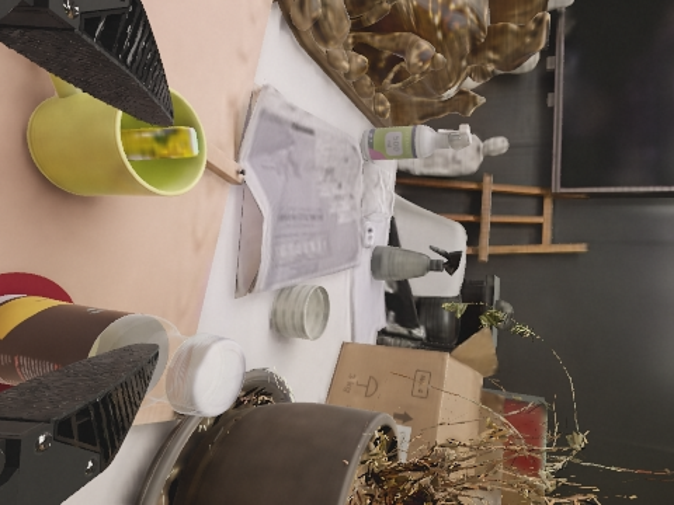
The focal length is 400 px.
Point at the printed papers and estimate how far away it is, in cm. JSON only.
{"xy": [287, 212], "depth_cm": 58.7}
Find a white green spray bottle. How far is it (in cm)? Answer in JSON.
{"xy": [382, 149], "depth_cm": 86.1}
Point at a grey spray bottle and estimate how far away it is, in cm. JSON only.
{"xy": [402, 261], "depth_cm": 93.1}
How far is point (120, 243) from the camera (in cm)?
36.3
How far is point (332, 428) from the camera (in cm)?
41.6
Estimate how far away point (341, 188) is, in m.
0.78
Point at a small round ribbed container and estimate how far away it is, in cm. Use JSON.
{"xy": [298, 310], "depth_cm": 57.4}
